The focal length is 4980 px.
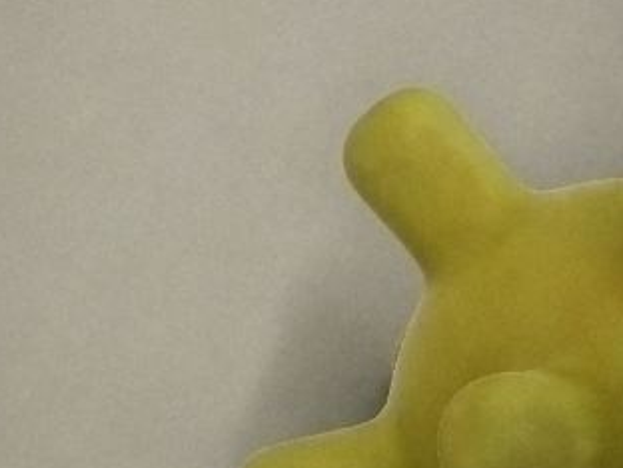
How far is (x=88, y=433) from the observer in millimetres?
524

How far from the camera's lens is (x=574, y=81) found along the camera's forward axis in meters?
0.54

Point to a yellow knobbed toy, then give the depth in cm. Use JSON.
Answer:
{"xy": [606, 367], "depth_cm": 46.8}

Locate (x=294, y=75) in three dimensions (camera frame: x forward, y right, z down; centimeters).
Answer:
(54.1, -0.2, -1.7)

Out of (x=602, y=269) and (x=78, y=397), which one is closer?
(x=602, y=269)

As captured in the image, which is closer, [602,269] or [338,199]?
[602,269]

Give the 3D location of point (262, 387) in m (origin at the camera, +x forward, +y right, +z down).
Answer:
(0.526, -0.005, 0.016)

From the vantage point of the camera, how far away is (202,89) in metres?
0.54

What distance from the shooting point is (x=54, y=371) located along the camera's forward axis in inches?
20.75

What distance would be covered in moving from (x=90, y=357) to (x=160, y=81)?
0.109ft

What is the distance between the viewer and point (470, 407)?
1.496 ft

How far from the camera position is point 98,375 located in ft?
1.73

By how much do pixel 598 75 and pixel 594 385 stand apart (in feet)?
0.27

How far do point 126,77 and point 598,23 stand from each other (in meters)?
0.05

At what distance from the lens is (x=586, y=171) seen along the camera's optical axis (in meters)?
0.54

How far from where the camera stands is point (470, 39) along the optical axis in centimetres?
54.3

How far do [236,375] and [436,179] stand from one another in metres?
0.05
